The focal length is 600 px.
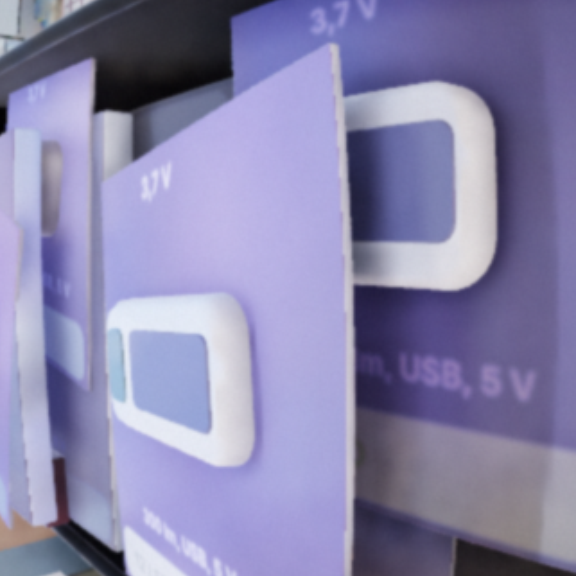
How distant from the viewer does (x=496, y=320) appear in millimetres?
141

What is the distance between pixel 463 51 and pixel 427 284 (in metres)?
0.061

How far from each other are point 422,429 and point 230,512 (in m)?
0.066

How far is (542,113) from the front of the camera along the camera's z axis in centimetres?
13.0

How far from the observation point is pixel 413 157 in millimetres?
139

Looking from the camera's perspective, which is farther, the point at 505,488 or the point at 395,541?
the point at 395,541

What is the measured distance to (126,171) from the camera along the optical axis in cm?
23.1

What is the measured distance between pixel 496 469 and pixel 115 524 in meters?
0.206

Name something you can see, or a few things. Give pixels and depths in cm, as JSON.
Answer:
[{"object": "purple product package", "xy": [243, 530], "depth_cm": 17.1}]

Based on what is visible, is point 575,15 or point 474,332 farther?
point 474,332

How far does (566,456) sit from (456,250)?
5.6cm

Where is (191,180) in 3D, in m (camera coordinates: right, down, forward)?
(-0.030, -0.034, 0.187)

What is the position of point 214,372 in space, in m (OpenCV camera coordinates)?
(-0.020, 0.023, 0.161)

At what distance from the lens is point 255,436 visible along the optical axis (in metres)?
0.163

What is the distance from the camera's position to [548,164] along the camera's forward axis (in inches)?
5.12

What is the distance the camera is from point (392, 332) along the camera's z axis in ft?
0.533

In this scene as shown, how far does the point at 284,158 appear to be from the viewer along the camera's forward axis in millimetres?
147

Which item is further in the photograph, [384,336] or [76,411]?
[76,411]
